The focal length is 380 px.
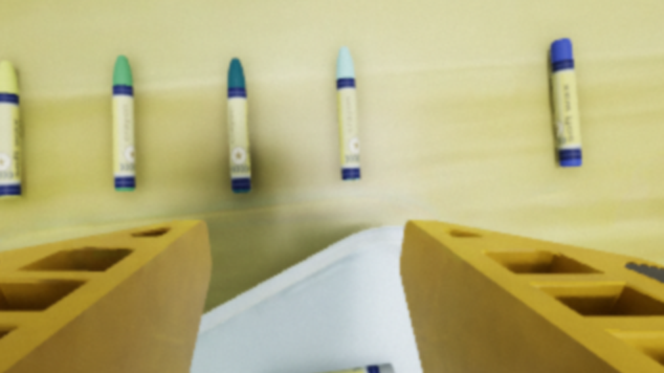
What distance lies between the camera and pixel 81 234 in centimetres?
19.5

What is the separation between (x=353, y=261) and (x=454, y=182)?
7.1 centimetres

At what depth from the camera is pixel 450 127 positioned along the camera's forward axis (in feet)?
0.714

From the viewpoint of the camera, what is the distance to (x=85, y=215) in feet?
0.641

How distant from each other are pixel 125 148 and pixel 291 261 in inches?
4.17

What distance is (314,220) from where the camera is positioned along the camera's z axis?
0.686 ft

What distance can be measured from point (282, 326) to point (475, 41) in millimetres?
190

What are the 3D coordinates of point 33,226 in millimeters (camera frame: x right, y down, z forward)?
(-161, 22, 192)

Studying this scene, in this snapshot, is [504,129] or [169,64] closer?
[169,64]

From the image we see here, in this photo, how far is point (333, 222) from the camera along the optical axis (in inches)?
8.28

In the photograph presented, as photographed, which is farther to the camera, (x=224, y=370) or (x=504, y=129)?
(x=504, y=129)

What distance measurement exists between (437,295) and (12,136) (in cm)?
22.4

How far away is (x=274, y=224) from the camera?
0.207m

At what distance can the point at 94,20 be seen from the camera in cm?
19.6

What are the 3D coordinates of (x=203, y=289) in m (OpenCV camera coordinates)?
(-0.027, 0.021, 0.078)

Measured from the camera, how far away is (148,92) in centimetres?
19.9
